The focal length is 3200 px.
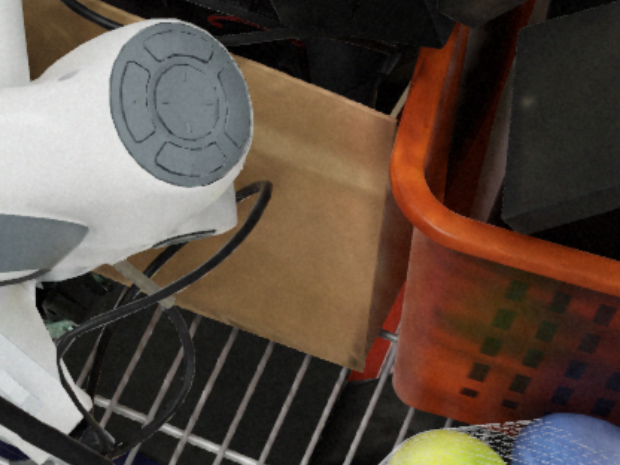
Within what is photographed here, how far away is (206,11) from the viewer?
156.6 centimetres

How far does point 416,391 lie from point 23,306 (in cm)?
26.4

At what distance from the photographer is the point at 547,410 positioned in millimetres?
1605

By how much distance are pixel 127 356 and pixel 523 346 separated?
1.807ft

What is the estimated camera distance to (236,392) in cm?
205.3

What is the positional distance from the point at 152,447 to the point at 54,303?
49.6cm

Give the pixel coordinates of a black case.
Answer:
(574, 114)

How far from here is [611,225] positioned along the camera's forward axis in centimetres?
151.3

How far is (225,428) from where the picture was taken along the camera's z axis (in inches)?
80.17

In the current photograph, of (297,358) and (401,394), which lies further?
(297,358)

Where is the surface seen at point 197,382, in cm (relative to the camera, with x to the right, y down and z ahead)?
(-7.2, 9.6, 205.2)

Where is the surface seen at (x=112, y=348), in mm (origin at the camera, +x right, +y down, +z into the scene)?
(-127, 74, 2055)

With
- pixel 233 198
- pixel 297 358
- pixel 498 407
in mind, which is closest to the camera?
pixel 233 198

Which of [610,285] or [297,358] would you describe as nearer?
[610,285]

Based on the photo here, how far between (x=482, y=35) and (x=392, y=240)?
11.4 cm

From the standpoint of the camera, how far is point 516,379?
5.193ft

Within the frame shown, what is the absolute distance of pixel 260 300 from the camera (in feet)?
5.344

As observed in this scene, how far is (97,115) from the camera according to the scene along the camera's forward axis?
1.285 meters
